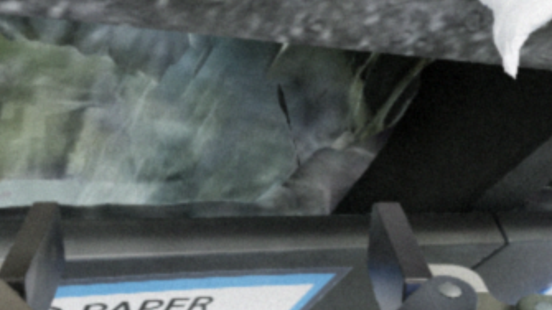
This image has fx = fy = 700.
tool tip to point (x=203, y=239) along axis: 8.7 centimetres
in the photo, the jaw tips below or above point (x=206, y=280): Above
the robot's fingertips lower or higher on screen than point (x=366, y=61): Lower
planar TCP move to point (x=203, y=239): Left 0.6 centimetres / down 6.7 centimetres
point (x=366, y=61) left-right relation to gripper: Right
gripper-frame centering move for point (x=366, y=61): Right 10.0 centimetres / down 4.1 centimetres
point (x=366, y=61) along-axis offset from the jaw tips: 26.6 centimetres
